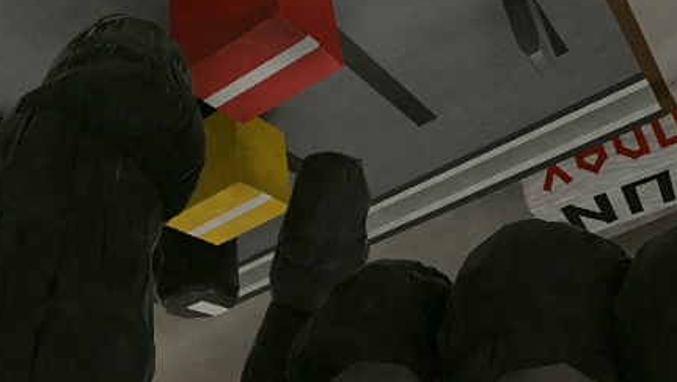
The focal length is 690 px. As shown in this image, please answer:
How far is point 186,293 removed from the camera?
0.195m

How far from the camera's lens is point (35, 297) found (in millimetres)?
52

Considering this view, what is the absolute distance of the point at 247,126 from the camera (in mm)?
160

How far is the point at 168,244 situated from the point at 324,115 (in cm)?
6.2

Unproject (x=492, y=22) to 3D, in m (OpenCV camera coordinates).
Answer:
(0.035, -0.038, 0.155)

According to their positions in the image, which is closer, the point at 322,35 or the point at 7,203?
the point at 7,203

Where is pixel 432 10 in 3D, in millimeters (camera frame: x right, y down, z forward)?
(21, -40, 149)

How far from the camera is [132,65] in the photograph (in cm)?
8.2

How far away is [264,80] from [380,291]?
0.063 metres

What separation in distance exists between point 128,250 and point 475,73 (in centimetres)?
12.3

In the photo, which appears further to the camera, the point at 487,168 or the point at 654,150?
the point at 654,150

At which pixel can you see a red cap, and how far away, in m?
[258, 16], 0.110 m

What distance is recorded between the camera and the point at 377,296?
67 millimetres

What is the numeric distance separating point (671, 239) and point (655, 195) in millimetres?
313

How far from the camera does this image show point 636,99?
194mm

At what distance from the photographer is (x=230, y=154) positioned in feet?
0.503

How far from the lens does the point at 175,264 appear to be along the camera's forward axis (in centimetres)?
19.8

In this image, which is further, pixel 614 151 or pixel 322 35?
pixel 614 151
